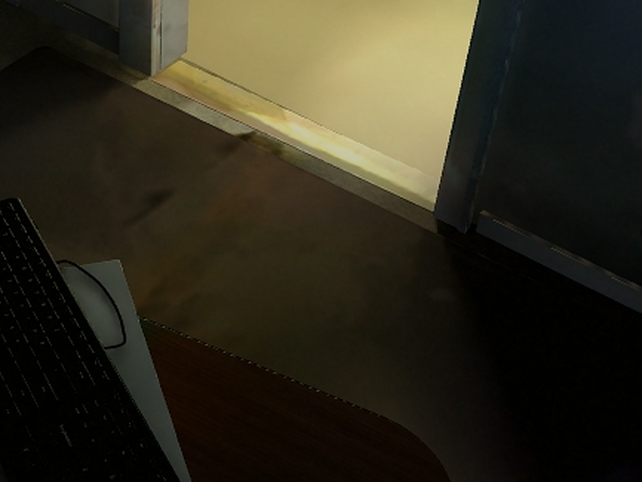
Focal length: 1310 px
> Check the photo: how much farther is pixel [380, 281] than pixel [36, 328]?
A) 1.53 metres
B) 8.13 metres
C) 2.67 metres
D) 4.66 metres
A)
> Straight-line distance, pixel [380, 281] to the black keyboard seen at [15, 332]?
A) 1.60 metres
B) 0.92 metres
A)
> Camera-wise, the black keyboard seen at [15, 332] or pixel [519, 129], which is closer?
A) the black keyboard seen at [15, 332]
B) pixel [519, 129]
A)
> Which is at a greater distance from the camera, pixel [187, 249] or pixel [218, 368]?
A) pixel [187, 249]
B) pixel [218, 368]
A)
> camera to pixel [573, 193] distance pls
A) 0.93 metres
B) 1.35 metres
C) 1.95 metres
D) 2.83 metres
D)
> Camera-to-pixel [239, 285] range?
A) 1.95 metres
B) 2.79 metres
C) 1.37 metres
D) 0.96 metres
B)
